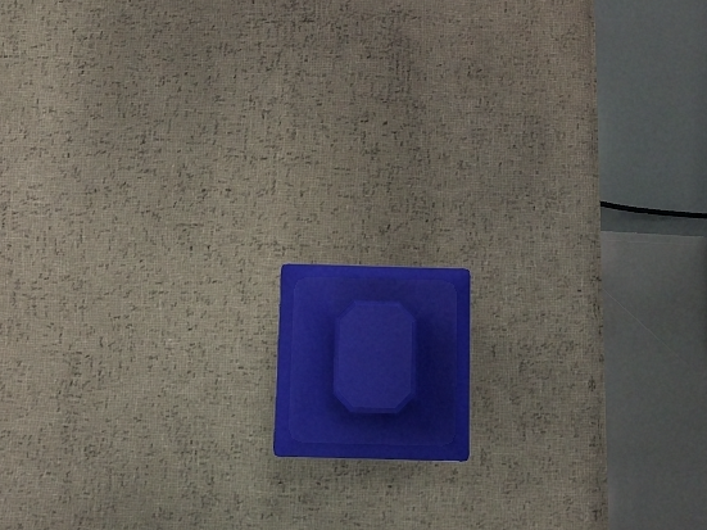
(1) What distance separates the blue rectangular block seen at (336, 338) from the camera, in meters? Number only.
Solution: 0.169
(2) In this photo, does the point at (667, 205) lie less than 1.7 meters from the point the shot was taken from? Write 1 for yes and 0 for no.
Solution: 1
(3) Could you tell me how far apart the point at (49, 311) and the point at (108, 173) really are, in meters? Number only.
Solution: 0.049
